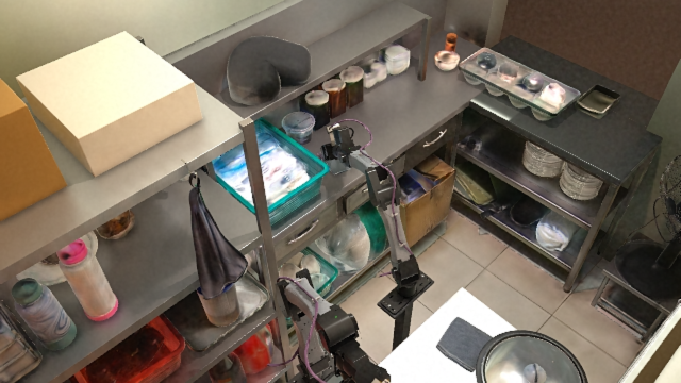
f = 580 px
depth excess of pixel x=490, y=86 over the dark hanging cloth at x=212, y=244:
1.02 meters
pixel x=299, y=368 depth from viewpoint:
1.70 meters
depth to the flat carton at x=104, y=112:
1.39 meters
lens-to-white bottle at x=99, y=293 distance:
1.56 meters
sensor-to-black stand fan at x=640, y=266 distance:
2.61 meters
